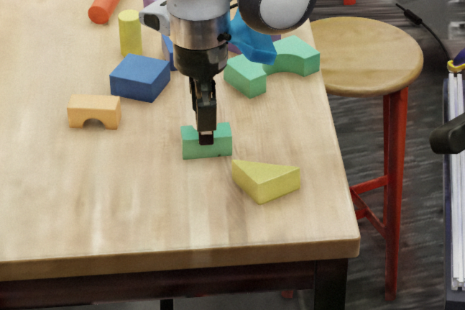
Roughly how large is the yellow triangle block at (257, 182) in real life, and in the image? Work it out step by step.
True size ≈ 10.2 cm
Opposite edges: (232, 180), (300, 188)
Size in pixels = sqrt((300 - 232)^2 + (188 - 180)^2) = 68 px
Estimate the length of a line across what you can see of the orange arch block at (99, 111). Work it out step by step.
True size ≈ 8.4 cm
Opposite edges: (67, 110), (121, 113)
Size in pixels = sqrt((121 - 67)^2 + (113 - 110)^2) = 54 px
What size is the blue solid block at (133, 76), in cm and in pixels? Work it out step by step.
True size ≈ 9.4 cm
Opposite edges: (111, 72), (167, 83)
Size in pixels = sqrt((167 - 111)^2 + (83 - 72)^2) = 57 px
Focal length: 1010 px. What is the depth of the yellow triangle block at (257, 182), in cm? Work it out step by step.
Distance from the camera = focal length * true size / size in pixels = 1010 * 10.2 / 68 = 151.5 cm
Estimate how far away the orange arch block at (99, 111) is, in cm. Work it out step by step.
Distance from the camera = focal length * true size / size in pixels = 1010 * 8.4 / 54 = 157.1 cm
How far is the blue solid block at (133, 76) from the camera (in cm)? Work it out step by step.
Distance from the camera = focal length * true size / size in pixels = 1010 * 9.4 / 57 = 166.6 cm
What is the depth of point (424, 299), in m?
2.723
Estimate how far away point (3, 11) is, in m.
1.867
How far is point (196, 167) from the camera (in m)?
1.536
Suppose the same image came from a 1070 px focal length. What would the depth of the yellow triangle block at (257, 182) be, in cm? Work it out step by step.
Distance from the camera = focal length * true size / size in pixels = 1070 * 10.2 / 68 = 160.5 cm
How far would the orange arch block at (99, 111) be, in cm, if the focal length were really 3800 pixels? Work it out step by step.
Distance from the camera = focal length * true size / size in pixels = 3800 * 8.4 / 54 = 591.1 cm
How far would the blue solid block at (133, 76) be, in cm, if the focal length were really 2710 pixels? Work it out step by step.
Distance from the camera = focal length * true size / size in pixels = 2710 * 9.4 / 57 = 446.9 cm
